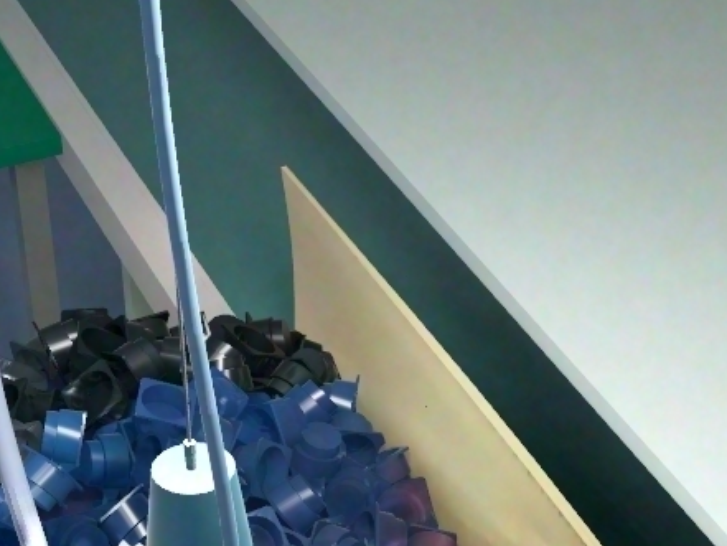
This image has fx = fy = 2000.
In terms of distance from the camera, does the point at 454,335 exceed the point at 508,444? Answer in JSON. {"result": true}
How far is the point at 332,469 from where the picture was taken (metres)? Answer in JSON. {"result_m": 1.51}
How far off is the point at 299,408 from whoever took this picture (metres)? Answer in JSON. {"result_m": 1.52}
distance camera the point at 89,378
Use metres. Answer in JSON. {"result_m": 1.50}
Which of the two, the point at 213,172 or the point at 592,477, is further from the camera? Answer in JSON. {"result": "point at 213,172"}
